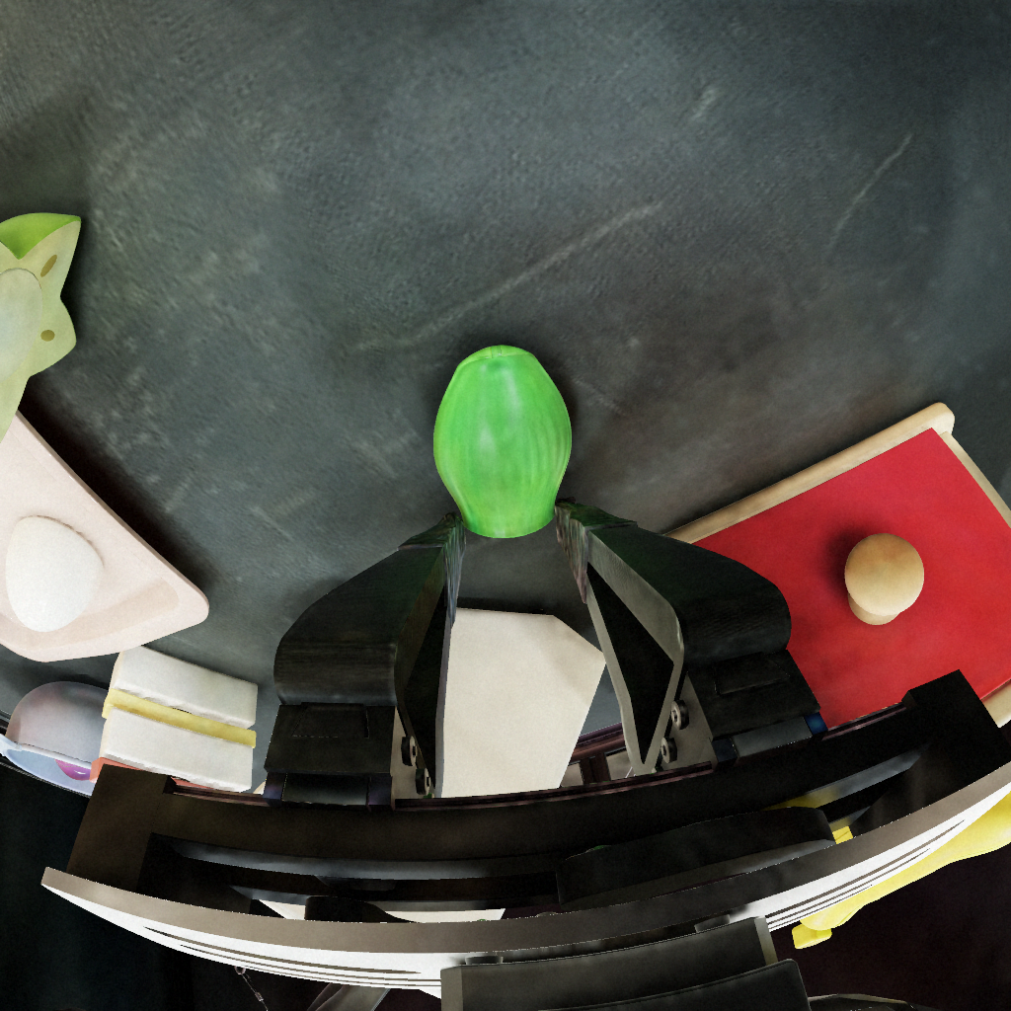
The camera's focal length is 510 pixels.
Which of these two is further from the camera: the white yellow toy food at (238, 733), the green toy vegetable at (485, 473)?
white yellow toy food
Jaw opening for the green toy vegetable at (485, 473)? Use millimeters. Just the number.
34
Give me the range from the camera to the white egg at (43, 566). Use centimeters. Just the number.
11.5
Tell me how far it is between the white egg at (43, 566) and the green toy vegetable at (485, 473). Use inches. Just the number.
5.6
